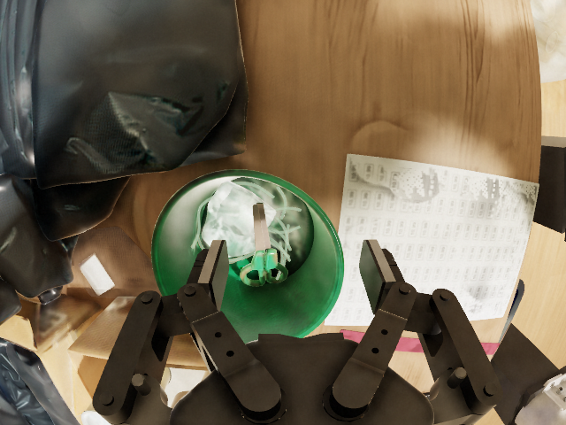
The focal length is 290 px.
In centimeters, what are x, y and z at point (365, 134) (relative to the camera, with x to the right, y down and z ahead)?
(8.9, -8.4, 30.0)

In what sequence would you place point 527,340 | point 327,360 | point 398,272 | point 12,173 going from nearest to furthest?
1. point 327,360
2. point 398,272
3. point 12,173
4. point 527,340

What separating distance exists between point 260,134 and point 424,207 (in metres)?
0.205

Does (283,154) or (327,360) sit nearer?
(327,360)

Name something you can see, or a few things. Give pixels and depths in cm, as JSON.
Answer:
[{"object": "green scissors", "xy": [264, 240], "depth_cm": 27.9}]

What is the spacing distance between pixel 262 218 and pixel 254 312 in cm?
10.3

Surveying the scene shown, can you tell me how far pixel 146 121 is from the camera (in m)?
0.223

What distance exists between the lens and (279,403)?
71 millimetres

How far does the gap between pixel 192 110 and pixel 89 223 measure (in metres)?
0.165

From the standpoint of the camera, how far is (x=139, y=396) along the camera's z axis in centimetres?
7.9

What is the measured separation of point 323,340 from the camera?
9.8 cm

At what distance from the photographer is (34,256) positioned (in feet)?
0.805

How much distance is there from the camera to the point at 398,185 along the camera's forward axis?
31.1cm

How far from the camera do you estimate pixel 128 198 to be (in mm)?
320

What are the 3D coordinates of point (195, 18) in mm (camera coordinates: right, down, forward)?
(-86, -189, 235)

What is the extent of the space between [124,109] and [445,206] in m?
0.351

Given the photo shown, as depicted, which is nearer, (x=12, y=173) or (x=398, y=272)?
(x=398, y=272)

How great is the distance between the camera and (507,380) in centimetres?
48.4
